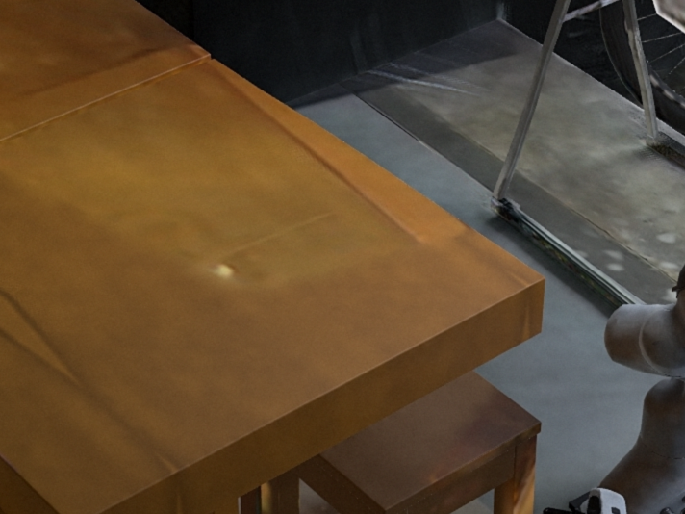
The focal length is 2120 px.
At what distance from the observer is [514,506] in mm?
3138

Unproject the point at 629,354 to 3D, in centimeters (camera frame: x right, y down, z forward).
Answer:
(45.3, 15.4, 335.6)

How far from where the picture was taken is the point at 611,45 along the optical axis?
4.834 m

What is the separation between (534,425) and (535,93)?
122.3 centimetres

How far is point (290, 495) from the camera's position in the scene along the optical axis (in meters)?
3.193

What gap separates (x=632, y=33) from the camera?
4249 mm

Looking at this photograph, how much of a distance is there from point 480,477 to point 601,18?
200.8 cm

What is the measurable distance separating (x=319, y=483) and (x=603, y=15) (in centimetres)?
206.0

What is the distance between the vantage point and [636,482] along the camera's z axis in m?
3.493

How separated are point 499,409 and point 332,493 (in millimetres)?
276

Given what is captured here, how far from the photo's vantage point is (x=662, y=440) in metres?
3.453

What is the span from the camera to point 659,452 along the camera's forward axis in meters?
3.471

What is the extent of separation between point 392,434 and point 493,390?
180 millimetres

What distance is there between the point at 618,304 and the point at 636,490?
599 mm

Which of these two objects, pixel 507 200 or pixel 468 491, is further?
pixel 507 200

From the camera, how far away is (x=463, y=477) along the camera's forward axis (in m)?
3.021

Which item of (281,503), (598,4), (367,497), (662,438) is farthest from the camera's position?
(598,4)

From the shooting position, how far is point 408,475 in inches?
117.39

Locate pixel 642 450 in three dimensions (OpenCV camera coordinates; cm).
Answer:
(49.3, 31.9, 350.4)

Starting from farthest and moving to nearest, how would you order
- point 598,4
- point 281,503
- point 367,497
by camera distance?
point 598,4 → point 281,503 → point 367,497

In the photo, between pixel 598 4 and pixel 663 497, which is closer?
pixel 663 497

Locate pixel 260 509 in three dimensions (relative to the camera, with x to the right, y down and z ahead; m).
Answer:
(-0.129, 0.397, 3.343)

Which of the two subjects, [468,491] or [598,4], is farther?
[598,4]
